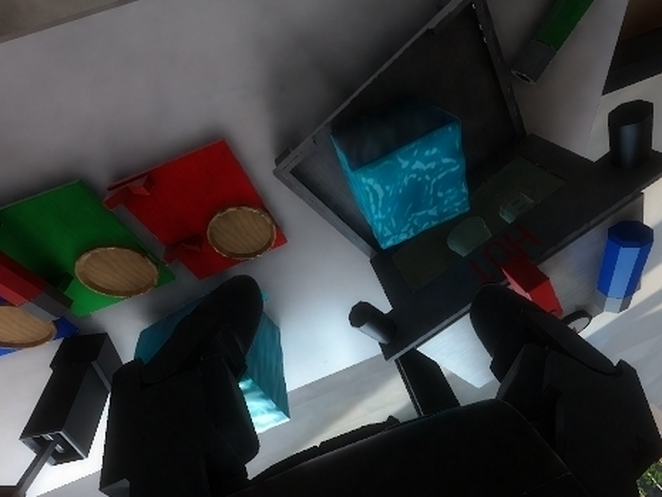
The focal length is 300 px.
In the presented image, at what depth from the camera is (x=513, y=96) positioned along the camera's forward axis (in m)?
0.197

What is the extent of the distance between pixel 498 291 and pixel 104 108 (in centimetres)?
22.2

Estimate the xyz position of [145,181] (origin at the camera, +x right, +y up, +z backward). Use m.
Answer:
(-0.110, 0.041, -0.196)

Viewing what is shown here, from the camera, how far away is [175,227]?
22.7 cm

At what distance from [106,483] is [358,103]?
7.37 inches

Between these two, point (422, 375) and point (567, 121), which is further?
point (422, 375)

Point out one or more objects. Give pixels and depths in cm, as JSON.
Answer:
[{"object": "red station", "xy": [180, 210], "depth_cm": 22.0}, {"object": "green handle", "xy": [536, 53], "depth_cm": 19.1}, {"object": "black rectangular block", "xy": [76, 372], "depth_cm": 25.2}]

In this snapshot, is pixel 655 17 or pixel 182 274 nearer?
pixel 182 274

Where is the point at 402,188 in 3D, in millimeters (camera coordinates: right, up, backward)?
(39, 32, -157)

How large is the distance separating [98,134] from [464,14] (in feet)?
0.716

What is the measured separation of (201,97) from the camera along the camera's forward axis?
186mm

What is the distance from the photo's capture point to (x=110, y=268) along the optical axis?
237 millimetres

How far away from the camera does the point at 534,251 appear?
0.546 feet

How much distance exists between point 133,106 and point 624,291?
31.3 centimetres

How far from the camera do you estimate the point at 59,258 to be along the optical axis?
0.737 ft

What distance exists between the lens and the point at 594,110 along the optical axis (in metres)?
0.245

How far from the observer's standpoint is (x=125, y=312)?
0.273 m

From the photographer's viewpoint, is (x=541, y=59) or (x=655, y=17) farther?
(x=655, y=17)
